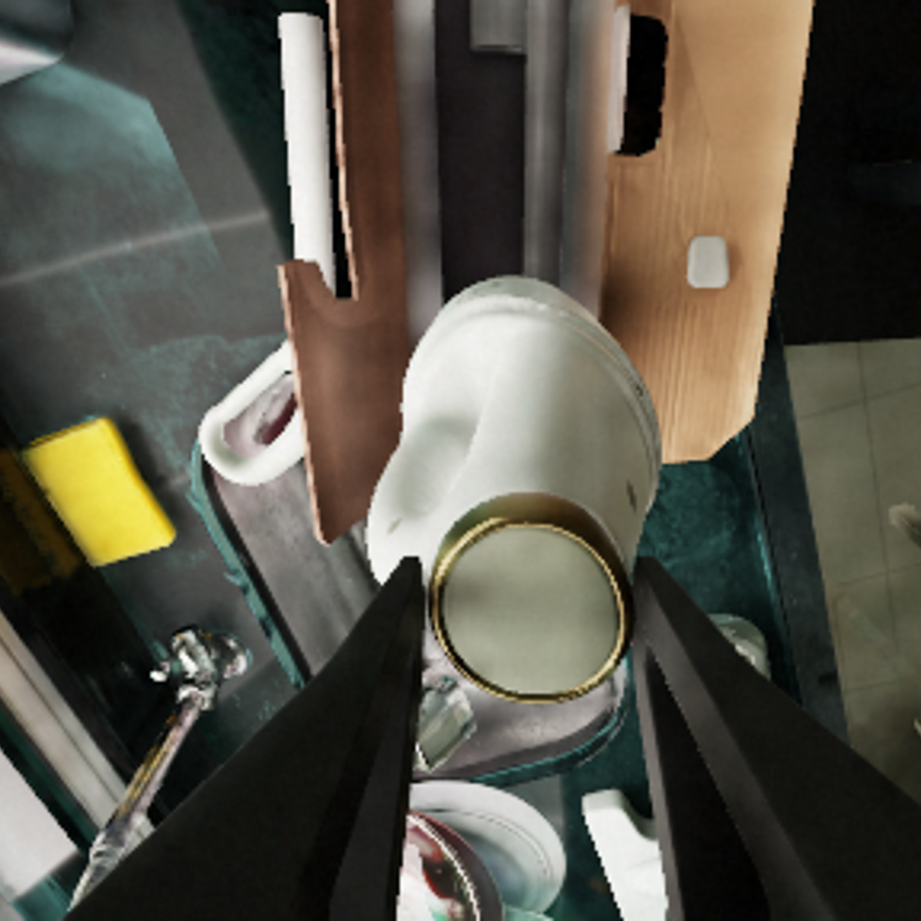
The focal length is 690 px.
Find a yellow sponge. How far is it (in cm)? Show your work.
Position in the image: (113, 497)
Opposite edges: (64, 432), (134, 553)
Size in the image = √((134 - 64)² + (553 - 432)²) = 140 px
True size ≈ 11.0 cm
Distance from the camera = focal length × true size / size in the image = 690 × 11.0 / 140 = 54.2 cm
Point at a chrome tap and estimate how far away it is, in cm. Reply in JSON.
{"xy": [212, 663], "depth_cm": 60.0}
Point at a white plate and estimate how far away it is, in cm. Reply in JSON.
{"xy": [497, 823], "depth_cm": 69.0}
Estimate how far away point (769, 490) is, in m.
0.546
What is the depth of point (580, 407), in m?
0.142
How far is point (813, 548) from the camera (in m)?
0.566
